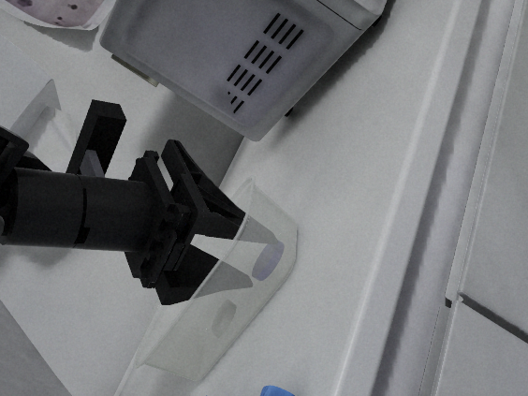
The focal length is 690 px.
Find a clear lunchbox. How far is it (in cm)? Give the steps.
Pixel: (236, 286)
Edge pixels: (159, 369), (281, 207)
Size in pixels = √((281 − 159)² + (369 − 207)²) = 203 px
True size ≈ 16.7 cm
Distance from the camera = focal length × true size / size in pixels = 690 × 16.7 / 203 = 56.8 cm
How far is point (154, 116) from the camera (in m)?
1.058
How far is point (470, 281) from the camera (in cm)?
43.3
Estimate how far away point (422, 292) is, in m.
0.440
